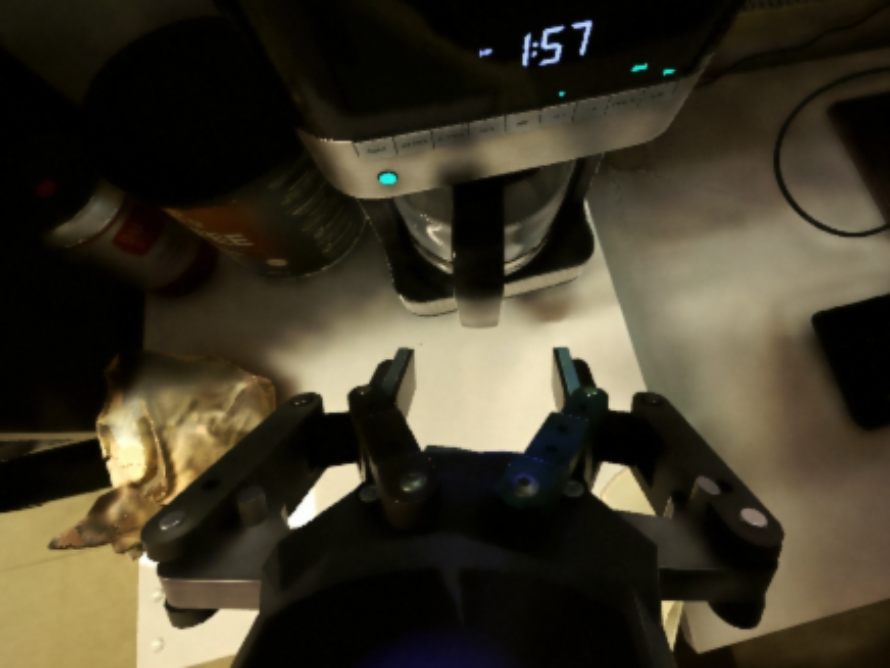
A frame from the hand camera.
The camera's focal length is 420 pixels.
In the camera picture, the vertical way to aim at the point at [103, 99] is up.
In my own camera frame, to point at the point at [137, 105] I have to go up.
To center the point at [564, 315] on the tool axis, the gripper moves 3.0 inches to the right and 2.5 inches down.
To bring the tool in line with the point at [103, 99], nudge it left.
